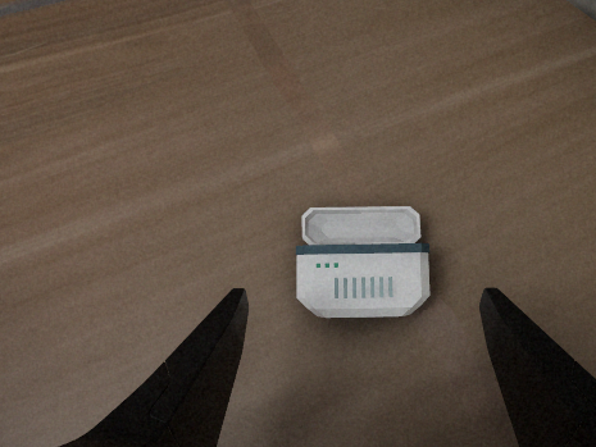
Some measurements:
The separation between the fingertips and the surface at (287, 22) measures 0.270 m.
